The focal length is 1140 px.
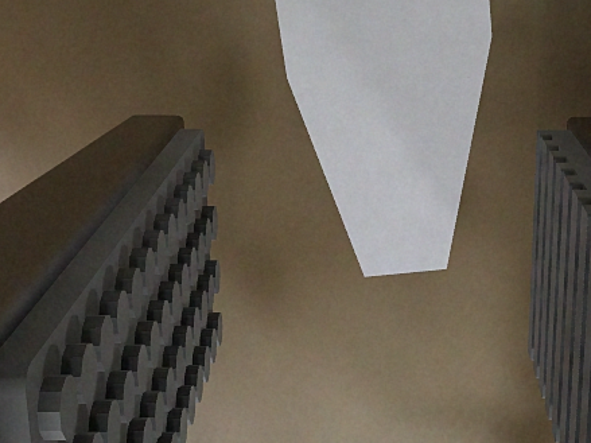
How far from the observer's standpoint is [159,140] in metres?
0.10

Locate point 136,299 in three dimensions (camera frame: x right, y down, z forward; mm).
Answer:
(-10, 5, 72)

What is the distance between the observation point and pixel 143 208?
79 millimetres

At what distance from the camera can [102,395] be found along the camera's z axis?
68mm

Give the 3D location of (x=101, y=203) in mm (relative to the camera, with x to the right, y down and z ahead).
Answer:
(-13, -1, 77)

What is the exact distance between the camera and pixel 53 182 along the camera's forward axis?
82mm

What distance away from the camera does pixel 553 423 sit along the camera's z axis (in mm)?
91

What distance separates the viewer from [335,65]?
105 mm

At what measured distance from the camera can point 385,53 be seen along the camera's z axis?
4.09 inches

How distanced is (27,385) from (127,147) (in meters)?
0.04

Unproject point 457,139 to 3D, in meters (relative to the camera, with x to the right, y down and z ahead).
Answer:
(0.015, -0.008, 0.106)

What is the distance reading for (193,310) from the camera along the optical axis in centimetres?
9.4

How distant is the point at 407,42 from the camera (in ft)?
0.34
